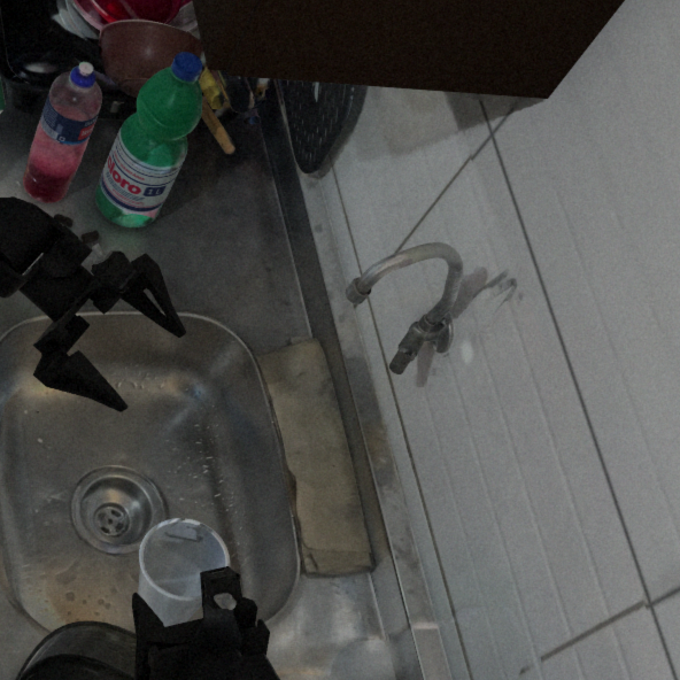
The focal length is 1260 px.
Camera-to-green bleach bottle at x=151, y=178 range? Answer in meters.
1.58 m.
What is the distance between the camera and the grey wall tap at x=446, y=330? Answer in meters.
1.43 m.
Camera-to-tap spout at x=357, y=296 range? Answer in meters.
1.25 m.
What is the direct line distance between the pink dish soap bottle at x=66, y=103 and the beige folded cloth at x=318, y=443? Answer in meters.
0.52 m.
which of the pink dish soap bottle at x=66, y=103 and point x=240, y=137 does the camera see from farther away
Point x=240, y=137.
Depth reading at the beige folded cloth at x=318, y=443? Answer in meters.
1.60 m.
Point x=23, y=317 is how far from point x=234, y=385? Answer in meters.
0.30 m.
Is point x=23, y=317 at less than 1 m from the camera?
No.
